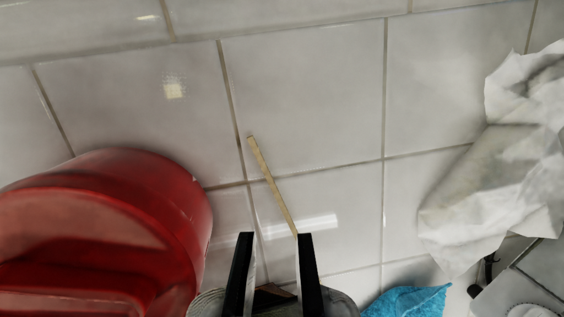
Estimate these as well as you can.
<question>Is the spot at column 177, row 83 more distant from the camera than 0.1 meters? Return a boolean.</question>
<answer>True</answer>
<question>What is the distance between the camera and the spot at column 160, row 222? In m, please. Just the number.</question>
<answer>0.116</answer>
<question>Quick one: depth of the thin wooden skewer at column 251, row 144? In m, please. Just the number.</question>
<answer>0.168</answer>
